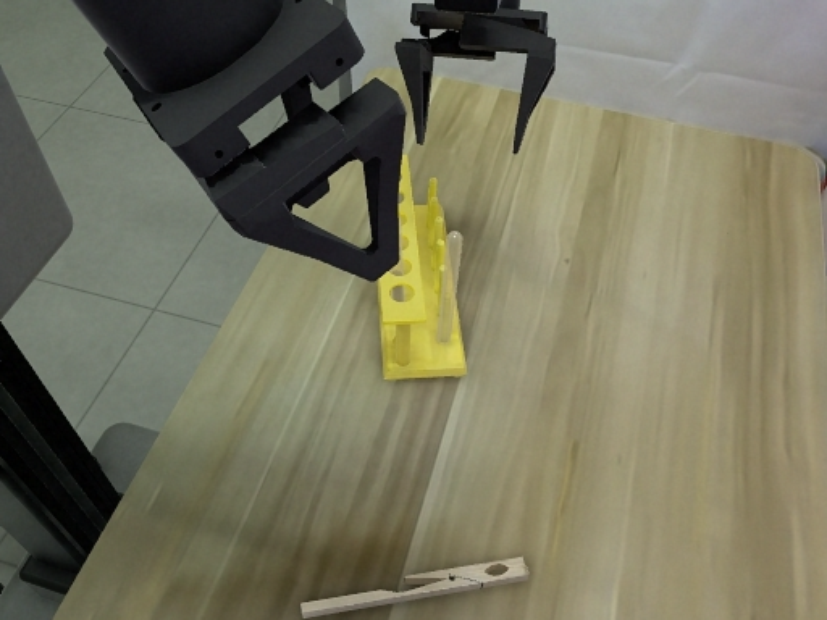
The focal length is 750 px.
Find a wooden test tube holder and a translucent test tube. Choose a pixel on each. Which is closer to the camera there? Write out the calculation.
Wooden test tube holder: at (480, 572), depth ≈ 59.6 cm
Translucent test tube: at (449, 286), depth ≈ 66.7 cm
Depths: 59.6 < 66.7
Closer to the camera: wooden test tube holder
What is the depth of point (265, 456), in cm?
67.1
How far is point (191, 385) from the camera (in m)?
0.717
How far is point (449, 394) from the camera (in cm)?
71.5
